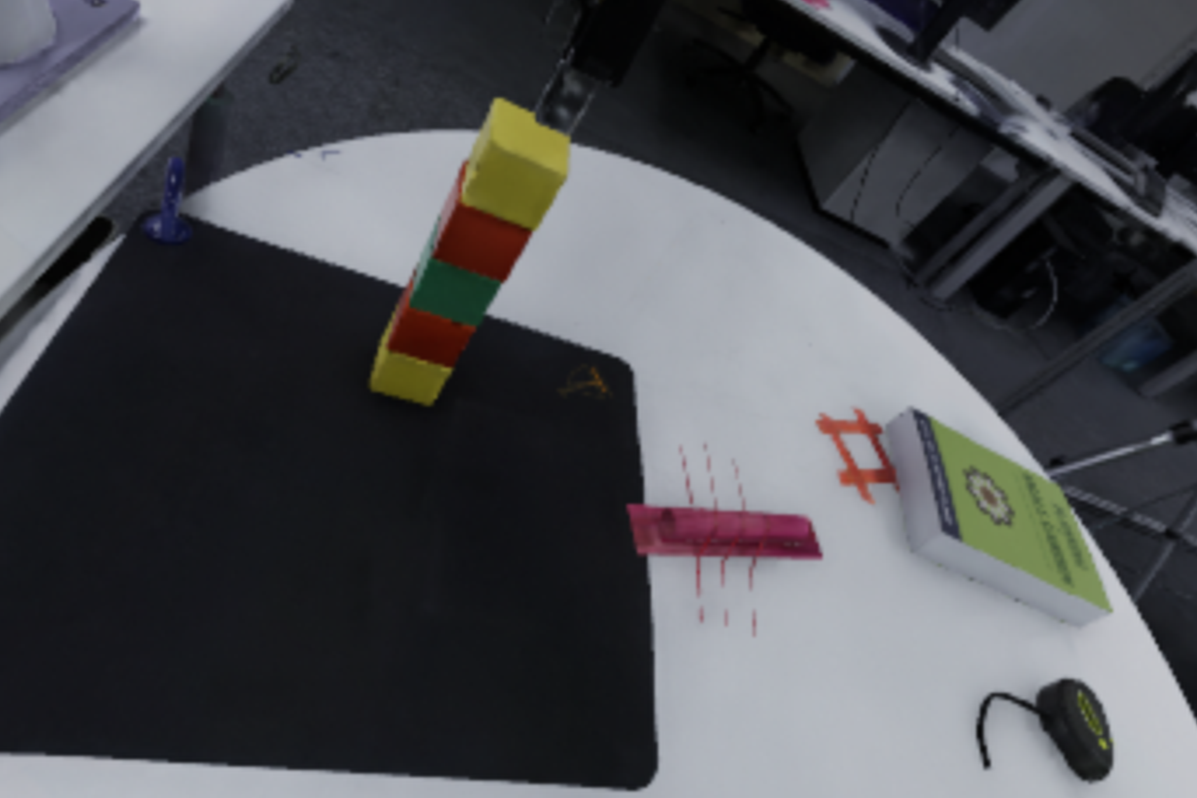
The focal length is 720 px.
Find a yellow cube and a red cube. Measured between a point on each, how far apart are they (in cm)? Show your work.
Yellow cube: at (512, 152), depth ≈ 40.9 cm
Red cube: at (495, 257), depth ≈ 46.4 cm
Difference in the image plane ≈ 5.9 cm
Depth difference = 46.4 - 40.9 = 5.5 cm
Distance = √(difference in the image plane² + depth difference²) = √(5.9² + 5.5²) = 8.1 cm
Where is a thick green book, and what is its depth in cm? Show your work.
Position in the image: (1034, 540)
Opposite edges: (896, 471), (1101, 580)
Apparent size = √((1101 - 896)² + (580 - 471)²) = 232 px
Real size ≈ 27.2 cm
Depth = focal length × real size / apparent size = 720 × 27.2 / 232 = 84.4 cm
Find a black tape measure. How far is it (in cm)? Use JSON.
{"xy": [1069, 729], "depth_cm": 67.7}
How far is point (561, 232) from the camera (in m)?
0.814
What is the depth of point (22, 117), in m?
0.526
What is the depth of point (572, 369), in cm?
68.1
